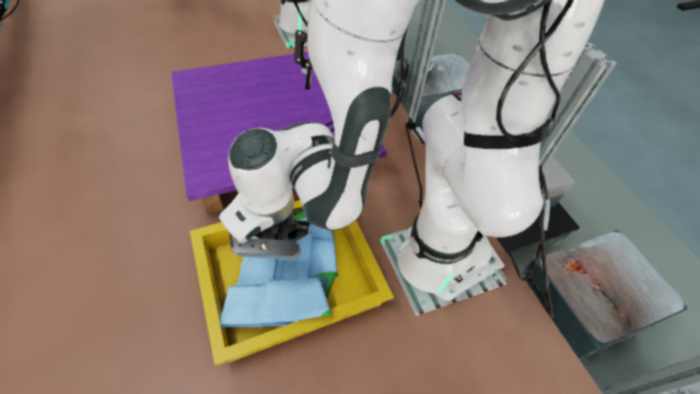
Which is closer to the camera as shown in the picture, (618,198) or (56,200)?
(56,200)

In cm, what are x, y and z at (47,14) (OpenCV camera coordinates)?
(-111.2, -67.0, 140.6)

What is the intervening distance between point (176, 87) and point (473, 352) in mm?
979

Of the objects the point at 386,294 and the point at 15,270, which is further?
the point at 15,270

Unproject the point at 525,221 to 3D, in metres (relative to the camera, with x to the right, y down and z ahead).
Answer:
(0.234, 0.033, 0.509)

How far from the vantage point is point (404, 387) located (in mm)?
717

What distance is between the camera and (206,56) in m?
1.31

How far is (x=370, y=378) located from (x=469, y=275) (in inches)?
11.90

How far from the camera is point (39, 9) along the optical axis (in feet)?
4.68

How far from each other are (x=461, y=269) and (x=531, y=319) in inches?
7.97

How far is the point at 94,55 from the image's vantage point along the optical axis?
1276 millimetres

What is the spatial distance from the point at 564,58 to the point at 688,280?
1.96 m

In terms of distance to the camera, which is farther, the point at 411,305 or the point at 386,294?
the point at 411,305

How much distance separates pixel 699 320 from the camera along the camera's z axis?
163.2 cm

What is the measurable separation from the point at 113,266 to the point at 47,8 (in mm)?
1219

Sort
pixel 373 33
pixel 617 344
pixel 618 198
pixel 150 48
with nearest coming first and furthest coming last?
pixel 373 33 < pixel 150 48 < pixel 617 344 < pixel 618 198

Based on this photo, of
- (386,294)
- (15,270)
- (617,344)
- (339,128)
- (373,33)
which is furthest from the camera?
(617,344)

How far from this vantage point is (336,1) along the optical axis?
0.38m

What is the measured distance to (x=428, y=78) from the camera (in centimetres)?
179.7

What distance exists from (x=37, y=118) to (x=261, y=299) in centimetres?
89.6

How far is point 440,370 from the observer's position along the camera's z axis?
740mm

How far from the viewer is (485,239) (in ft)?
2.68

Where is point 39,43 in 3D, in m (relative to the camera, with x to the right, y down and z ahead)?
(-1.053, -0.522, 1.298)
